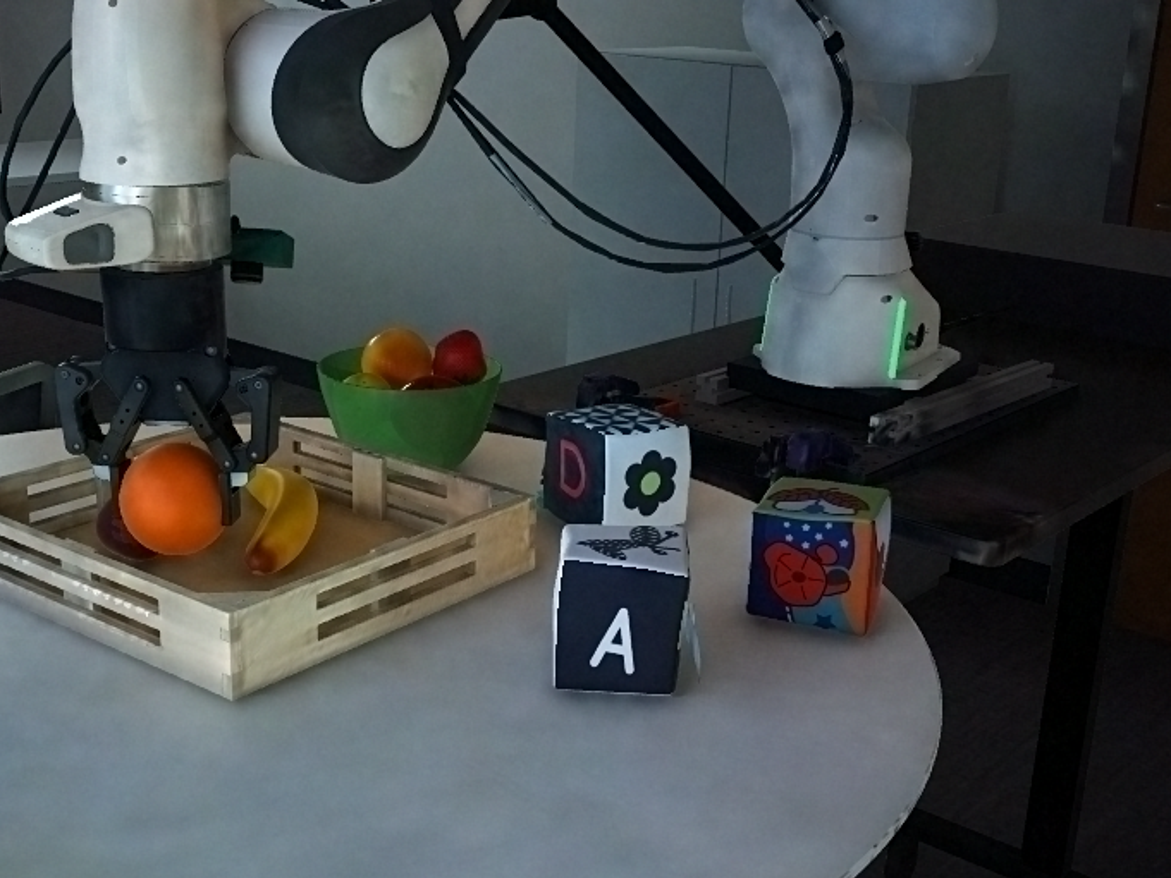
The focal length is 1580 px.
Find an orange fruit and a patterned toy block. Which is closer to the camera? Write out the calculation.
Orange fruit: pixel (162, 504), depth ≈ 100.1 cm
Patterned toy block: pixel (637, 480), depth ≈ 117.9 cm
Compare the depths: 100.1 < 117.9
Answer: orange fruit
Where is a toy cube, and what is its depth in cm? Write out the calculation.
Position in the image: (631, 624)
Edges: (626, 525), (626, 693)
Apparent size = 693 - 525 = 168 px
True size ≈ 10.7 cm
Distance from the camera = focal length * true size / apparent size = 1580 * 10.7 / 168 = 100.6 cm
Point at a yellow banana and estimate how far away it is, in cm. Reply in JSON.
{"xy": [294, 512], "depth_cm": 110.6}
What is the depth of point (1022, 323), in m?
2.05
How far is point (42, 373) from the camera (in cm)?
176.0
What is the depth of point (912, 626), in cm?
105.9
